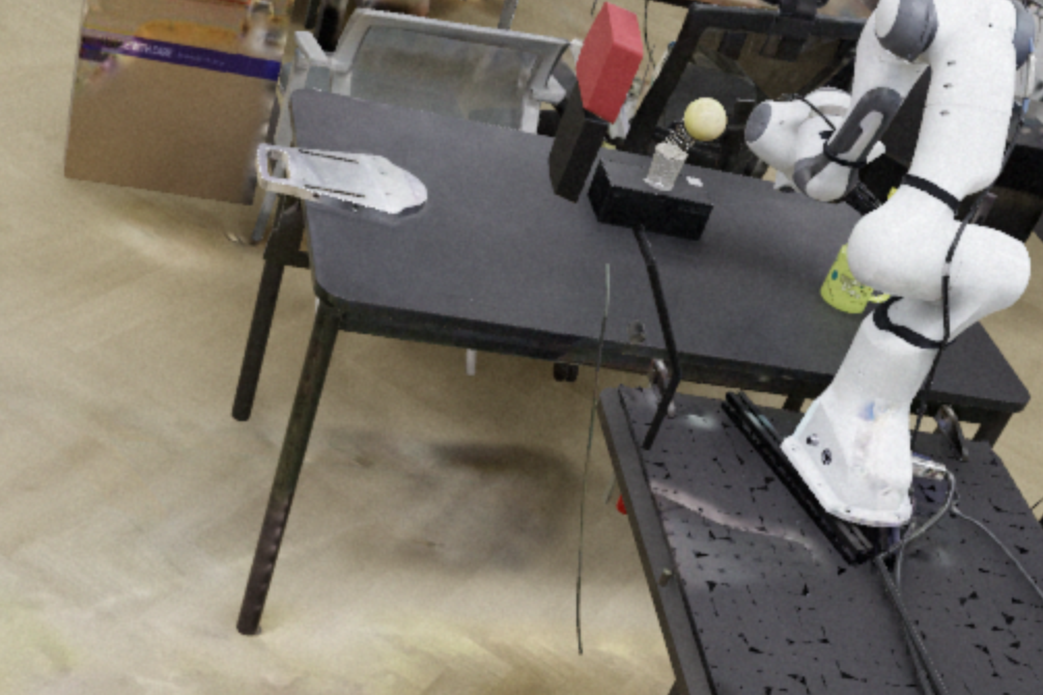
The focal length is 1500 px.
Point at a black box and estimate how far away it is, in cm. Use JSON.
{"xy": [677, 220], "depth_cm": 271.2}
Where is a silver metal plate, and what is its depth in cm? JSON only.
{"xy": [309, 179], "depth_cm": 244.5}
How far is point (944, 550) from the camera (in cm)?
215.3
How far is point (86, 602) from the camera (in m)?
2.619
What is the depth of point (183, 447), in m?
3.017
